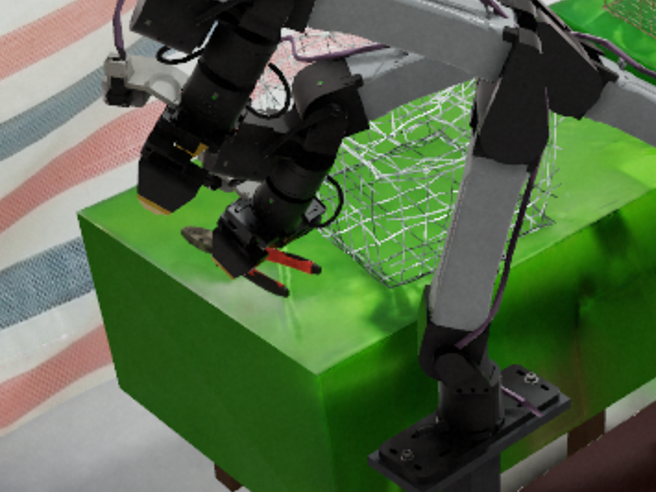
pixel (x=496, y=178) distance from viewpoint (m) ... 2.0
viewer distance to pixel (x=350, y=74) (m) ... 2.2
depth separation pixel (x=619, y=115) to pixel (x=108, y=152) (m) ... 0.6
